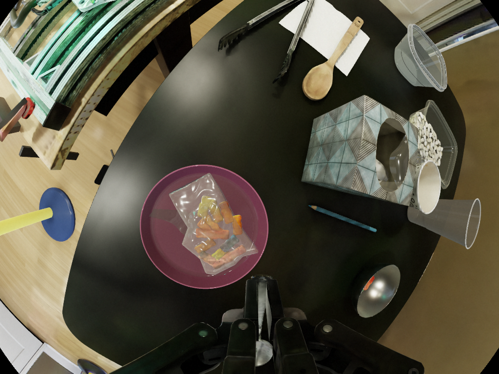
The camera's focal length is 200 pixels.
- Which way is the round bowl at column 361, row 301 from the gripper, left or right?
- I'd say right.
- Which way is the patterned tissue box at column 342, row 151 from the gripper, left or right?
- I'd say right.
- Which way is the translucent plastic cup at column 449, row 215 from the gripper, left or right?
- I'd say right.
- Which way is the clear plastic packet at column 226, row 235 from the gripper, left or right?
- I'd say left.
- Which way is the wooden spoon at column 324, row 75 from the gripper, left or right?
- I'd say right.
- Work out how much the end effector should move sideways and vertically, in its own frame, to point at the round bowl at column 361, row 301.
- It's 235mm right and 214mm down.
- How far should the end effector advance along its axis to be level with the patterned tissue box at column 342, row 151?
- 112mm forward.
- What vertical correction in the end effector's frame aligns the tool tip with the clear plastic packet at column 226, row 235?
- Go 25mm down.
